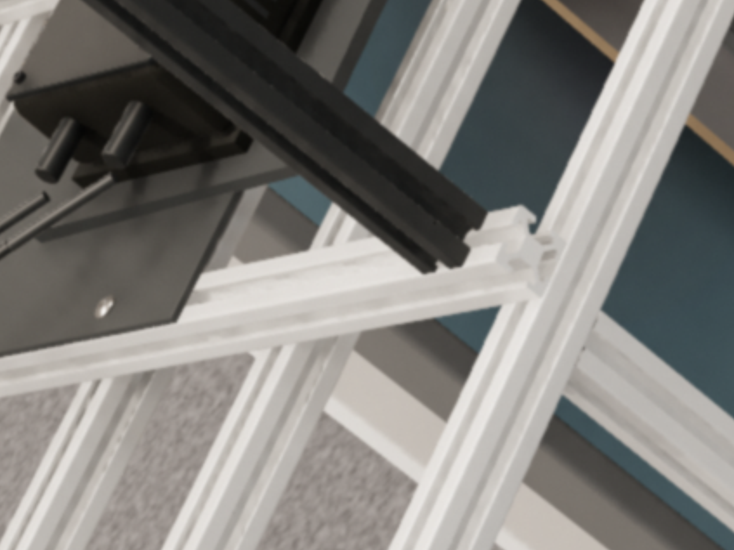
depth of the spot at (42, 358): 1.46 metres
distant one of the spot at (452, 170), the spot at (328, 325): the spot at (452, 170)
the spot at (89, 247) depth value: 1.46 metres
Euclidean the spot at (42, 358)–the spot at (452, 170): 0.53 metres
distance camera to the spot at (387, 526): 2.54 metres
